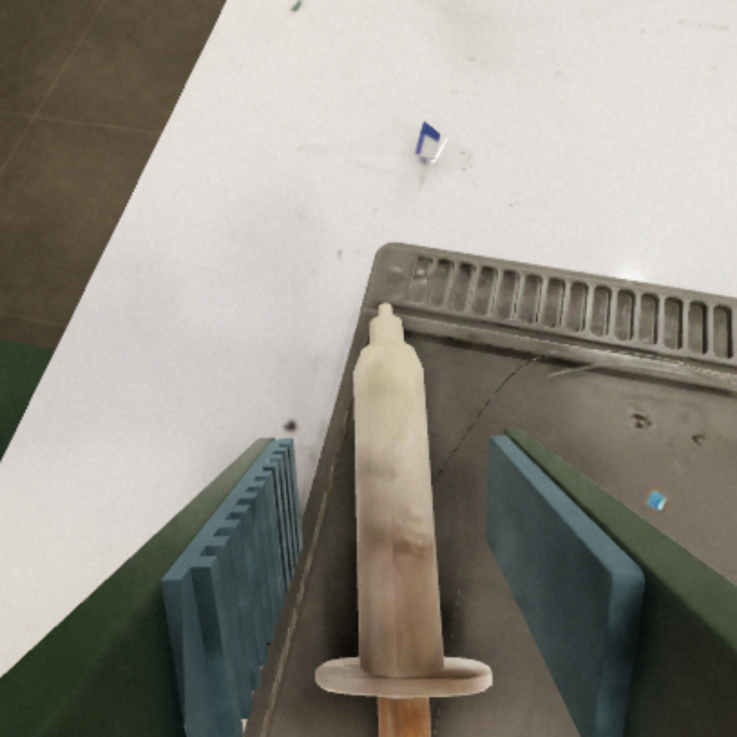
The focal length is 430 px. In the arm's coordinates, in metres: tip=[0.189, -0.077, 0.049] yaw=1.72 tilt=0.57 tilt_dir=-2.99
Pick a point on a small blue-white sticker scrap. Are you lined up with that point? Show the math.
Small blue-white sticker scrap: at (431, 145)
Going straight down, the gripper lands at: (389, 493)
Error right in the image ≈ 0.017 m
Error up in the image ≈ 0.108 m
Image right, in the arm's axes = (cos(yaw), sin(yaw)) = (cos(1.72), sin(1.72)) = (-0.149, 0.989)
Image up, in the arm's axes = (-sin(yaw), cos(yaw)) = (-0.989, -0.149)
Move = error right × image right + error up × image up = 0.017 × (-0.149, 0.989) + 0.108 × (-0.989, -0.149) = (-0.109, 0.001) m
Target = tip + move = (0.189, -0.077) + (-0.109, 0.001) = (0.080, -0.076) m
Length of the move = √((-0.109)² + 0.001²) = 0.109 m
Lined up (within 0.02 m)? 0.109 ≥ 0.02, so no
